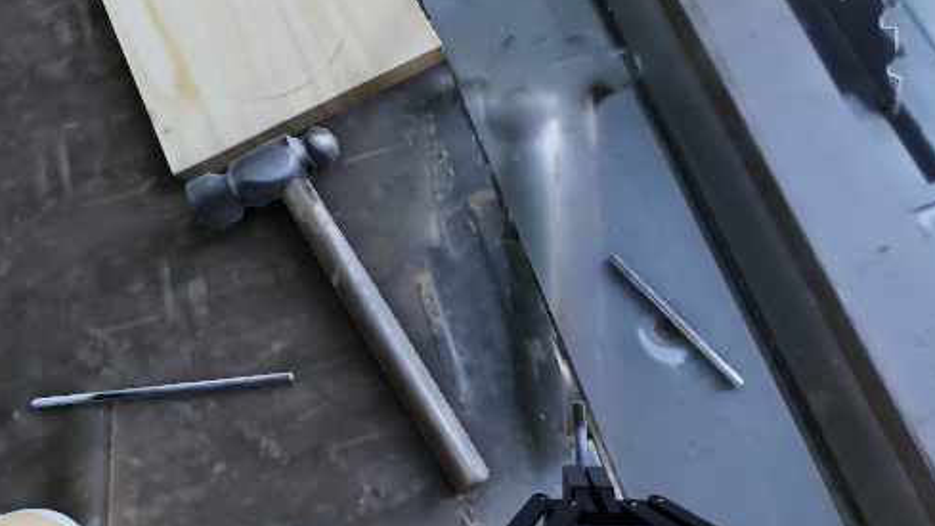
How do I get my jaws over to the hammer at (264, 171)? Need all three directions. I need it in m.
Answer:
Left 0.181 m, up 0.152 m, forward 0.094 m.
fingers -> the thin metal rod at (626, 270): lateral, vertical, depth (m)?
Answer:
Right 0.051 m, up 0.088 m, forward 0.101 m.
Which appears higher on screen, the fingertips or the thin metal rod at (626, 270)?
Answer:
The thin metal rod at (626, 270).
